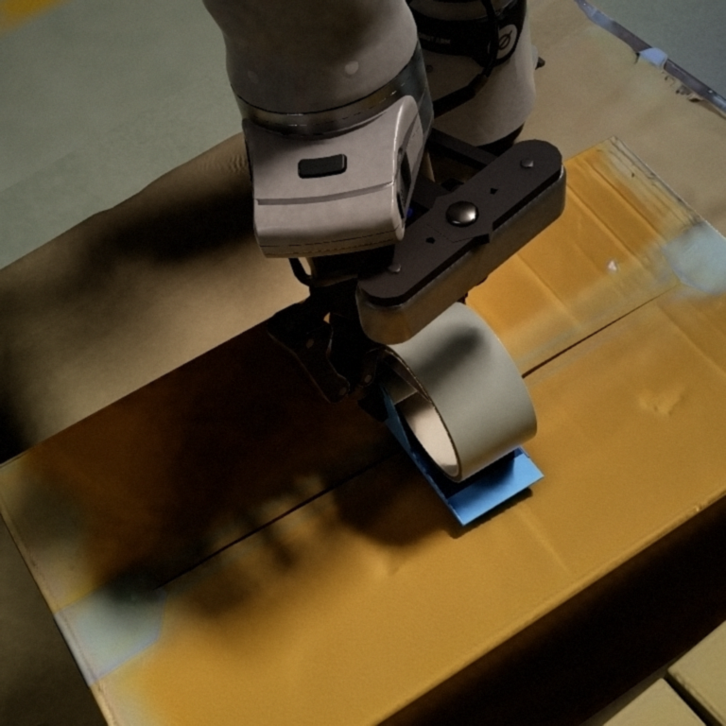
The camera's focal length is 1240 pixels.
### I want the one farther from the camera, point (79, 704) or point (659, 447).
A) point (659, 447) B) point (79, 704)
B

### camera-to-point (171, 353) minus camera-to-point (392, 657)?
A) 15 centimeters B) 27 centimeters C) 9 centimeters D) 48 centimeters
D

### please estimate depth for point (509, 398)
A) 122 centimeters B) 231 centimeters C) 65 centimeters D) 34 centimeters
C

### At what distance from the camera does the tape dispenser @ (458, 449) appear?
A) 64 centimeters B) 34 centimeters C) 122 centimeters
A

### What's the depth of point (661, 150) in this frame?
A) 183 centimeters B) 122 centimeters
B

